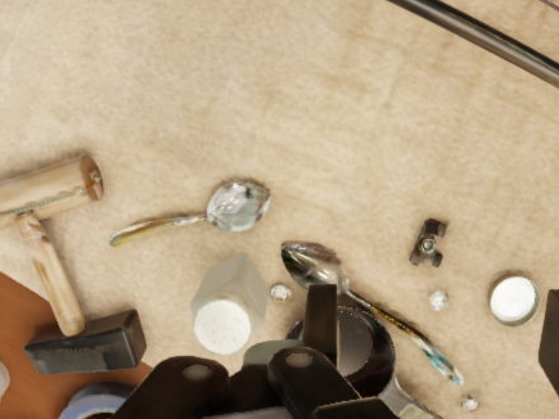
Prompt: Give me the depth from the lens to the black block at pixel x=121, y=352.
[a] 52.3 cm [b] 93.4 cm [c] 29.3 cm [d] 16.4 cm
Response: [a]

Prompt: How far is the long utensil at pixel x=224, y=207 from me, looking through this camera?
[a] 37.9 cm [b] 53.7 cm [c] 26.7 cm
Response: [b]

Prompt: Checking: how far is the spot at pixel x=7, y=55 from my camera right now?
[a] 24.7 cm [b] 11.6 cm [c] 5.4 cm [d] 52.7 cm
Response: [d]

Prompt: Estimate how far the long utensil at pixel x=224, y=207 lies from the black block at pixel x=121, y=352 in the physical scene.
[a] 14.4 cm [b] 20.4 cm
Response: [a]

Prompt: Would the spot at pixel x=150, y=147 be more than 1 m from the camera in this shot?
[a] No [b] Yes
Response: [a]

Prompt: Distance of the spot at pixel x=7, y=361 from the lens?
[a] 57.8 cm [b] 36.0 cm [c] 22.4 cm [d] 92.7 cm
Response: [a]

